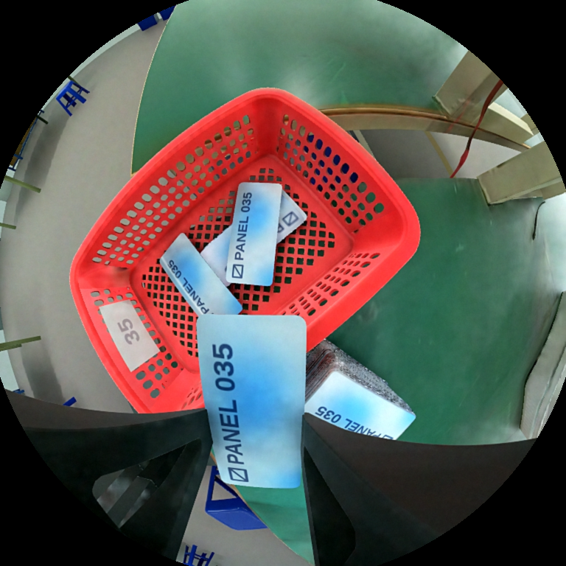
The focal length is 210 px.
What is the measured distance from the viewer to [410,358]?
157mm

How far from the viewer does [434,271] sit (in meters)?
0.158

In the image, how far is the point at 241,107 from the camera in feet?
0.341

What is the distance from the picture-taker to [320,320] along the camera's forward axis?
0.096m

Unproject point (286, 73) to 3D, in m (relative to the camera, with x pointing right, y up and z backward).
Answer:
(0.004, 0.273, -0.168)

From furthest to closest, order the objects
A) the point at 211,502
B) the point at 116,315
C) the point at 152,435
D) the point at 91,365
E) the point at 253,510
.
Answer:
1. the point at 91,365
2. the point at 211,502
3. the point at 253,510
4. the point at 116,315
5. the point at 152,435

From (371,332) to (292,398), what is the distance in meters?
0.121

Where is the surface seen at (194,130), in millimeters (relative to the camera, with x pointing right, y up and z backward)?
(-58, 100, -100)

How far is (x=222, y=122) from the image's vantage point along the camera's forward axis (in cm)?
10.7

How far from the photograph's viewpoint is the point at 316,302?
0.118m

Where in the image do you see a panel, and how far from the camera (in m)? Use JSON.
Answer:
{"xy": [272, 359], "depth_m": 0.062}

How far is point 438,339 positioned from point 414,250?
0.126m

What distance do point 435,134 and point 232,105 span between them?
64.54 inches

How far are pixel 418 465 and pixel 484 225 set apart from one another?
0.285m

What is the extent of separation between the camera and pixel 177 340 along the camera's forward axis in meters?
0.160

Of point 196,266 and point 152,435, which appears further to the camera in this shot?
point 196,266

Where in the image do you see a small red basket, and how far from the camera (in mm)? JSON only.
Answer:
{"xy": [378, 235], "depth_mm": 123}

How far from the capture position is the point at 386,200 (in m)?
0.104

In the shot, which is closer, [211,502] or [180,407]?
[180,407]
